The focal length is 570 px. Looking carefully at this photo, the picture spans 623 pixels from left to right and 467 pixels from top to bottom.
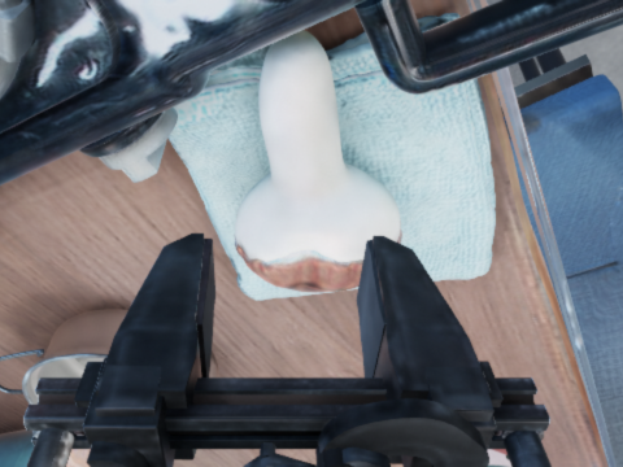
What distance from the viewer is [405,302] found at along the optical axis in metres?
0.124

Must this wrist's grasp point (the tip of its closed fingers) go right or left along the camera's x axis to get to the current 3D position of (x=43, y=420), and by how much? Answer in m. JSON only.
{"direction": "left", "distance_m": 0.044}

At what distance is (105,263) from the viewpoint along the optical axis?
250mm

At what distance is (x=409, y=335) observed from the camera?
11.5 cm

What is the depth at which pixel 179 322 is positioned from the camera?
0.116 m

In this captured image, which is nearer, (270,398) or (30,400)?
(270,398)

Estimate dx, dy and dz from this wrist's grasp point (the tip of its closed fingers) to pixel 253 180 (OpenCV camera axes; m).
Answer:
(-0.014, -0.028, 0.051)

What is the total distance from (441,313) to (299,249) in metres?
0.059

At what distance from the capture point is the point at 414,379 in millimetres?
107

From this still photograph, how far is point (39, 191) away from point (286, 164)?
0.380ft

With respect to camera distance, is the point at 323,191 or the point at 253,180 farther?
the point at 253,180

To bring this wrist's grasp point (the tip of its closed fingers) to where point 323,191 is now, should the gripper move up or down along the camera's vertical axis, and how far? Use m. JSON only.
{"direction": "up", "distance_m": 0.022}

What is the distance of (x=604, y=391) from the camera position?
0.486 m

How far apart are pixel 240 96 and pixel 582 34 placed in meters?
0.094

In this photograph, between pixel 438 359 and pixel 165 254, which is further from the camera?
pixel 165 254

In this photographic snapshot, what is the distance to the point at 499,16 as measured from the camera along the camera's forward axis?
0.127m

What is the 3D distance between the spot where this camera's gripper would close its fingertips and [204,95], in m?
0.065

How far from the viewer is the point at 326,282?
0.175 metres

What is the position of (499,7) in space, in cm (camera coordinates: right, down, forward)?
(4.2, -5.1, 13.0)

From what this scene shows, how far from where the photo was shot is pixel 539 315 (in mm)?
263

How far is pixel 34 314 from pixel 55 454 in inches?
8.02

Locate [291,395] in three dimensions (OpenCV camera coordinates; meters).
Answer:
(-0.004, 0.032, 0.113)

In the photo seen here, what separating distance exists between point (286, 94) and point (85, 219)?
0.125m

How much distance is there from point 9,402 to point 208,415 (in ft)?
1.034

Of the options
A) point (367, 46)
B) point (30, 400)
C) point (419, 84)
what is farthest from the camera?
point (30, 400)

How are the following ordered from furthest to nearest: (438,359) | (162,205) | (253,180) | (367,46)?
(162,205), (253,180), (367,46), (438,359)

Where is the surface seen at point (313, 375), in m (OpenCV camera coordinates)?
(0.001, 0.078, 0.312)
